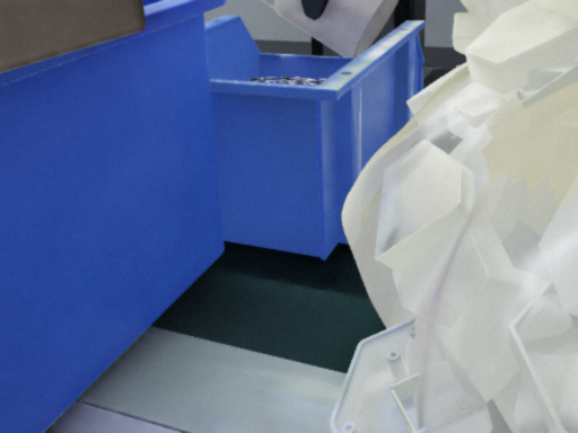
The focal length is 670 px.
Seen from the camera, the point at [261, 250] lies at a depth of 33 centimeters.
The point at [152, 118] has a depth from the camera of 25 centimeters.
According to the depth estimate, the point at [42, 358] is 21 centimeters from the camera.
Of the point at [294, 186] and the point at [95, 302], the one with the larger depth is the point at [294, 186].
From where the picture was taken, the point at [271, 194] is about 31 centimeters away.
